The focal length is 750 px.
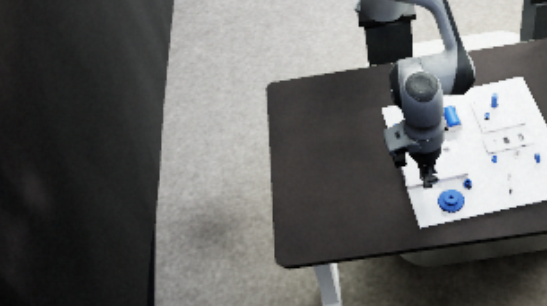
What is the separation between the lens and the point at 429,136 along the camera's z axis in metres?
1.58

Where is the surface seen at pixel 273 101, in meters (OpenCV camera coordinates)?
(0.001, -0.146, 2.098)

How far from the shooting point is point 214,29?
3.49 meters

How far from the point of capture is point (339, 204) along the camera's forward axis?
72.90 inches

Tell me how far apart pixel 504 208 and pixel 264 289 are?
1098 millimetres

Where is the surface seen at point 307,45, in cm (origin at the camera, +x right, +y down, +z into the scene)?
(15.2, -47.9, 331.2)

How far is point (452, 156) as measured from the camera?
1852mm

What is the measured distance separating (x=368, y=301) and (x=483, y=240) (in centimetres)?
85.9

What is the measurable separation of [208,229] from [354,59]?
986mm

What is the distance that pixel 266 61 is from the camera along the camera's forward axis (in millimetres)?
3297

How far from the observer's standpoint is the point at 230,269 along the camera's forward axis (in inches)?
106.27

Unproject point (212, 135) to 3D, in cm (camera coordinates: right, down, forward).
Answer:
(-25.0, -7.5, 309.5)

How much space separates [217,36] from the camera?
3451 mm

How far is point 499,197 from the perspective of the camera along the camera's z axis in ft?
5.82

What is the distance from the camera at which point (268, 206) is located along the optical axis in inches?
111.49

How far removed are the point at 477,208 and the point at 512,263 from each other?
84.6 centimetres

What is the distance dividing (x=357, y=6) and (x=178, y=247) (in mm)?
1142

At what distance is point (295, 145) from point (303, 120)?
0.285 feet
